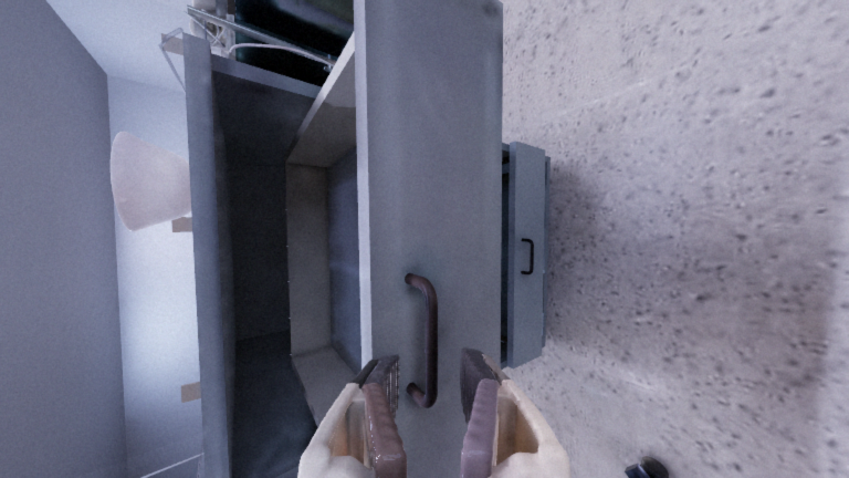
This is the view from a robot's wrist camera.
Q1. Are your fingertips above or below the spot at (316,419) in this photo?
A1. Above

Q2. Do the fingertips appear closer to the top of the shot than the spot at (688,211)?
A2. No

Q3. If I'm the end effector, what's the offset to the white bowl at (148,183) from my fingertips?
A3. 33.0 cm to the left, 14.1 cm up and 14.4 cm forward

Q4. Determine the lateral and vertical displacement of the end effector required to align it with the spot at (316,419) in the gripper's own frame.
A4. 18.7 cm to the left and 23.8 cm down

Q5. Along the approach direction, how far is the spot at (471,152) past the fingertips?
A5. 6.6 cm

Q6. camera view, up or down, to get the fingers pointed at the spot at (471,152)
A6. Up

